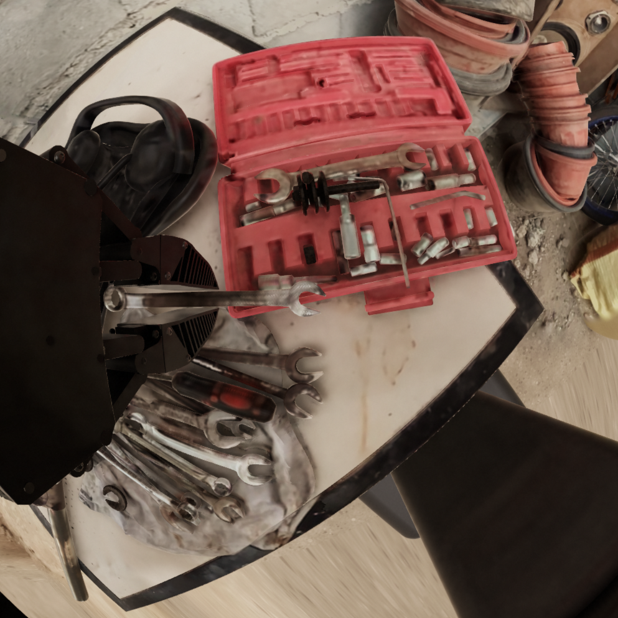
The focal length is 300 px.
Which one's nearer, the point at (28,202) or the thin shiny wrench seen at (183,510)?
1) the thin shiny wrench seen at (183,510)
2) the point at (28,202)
2) the point at (28,202)
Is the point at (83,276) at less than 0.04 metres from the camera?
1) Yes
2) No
2) No
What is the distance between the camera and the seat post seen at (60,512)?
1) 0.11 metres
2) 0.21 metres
2) 0.21 metres
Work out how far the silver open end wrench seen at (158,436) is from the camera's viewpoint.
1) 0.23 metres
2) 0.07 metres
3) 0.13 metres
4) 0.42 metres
1) 0.23 metres
